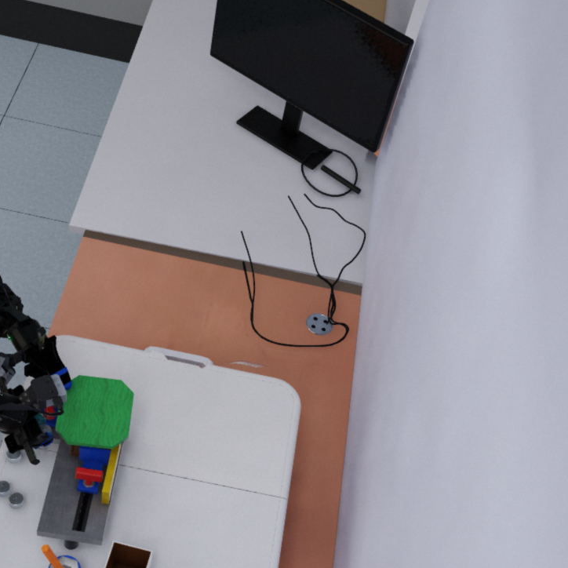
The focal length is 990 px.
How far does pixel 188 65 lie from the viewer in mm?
2868

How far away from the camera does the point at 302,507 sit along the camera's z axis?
199.9 cm

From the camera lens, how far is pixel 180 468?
69.17 inches

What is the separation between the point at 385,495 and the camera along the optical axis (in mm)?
1556

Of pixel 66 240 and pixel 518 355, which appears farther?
pixel 66 240

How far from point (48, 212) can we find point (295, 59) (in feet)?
4.100

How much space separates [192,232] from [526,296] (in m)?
1.490

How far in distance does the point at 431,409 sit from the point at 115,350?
755mm

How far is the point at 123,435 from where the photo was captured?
1617 millimetres

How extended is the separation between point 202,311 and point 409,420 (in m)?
0.889

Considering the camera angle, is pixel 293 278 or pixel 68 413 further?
pixel 293 278

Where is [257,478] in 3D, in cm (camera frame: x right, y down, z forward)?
(-4.8, 35.4, 177.0)

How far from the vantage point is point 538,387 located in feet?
3.058

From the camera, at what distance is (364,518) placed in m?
1.700

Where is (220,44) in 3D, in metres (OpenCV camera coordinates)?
(-0.170, -0.631, 2.653)

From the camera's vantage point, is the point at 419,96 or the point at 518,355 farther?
the point at 419,96

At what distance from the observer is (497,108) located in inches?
54.27
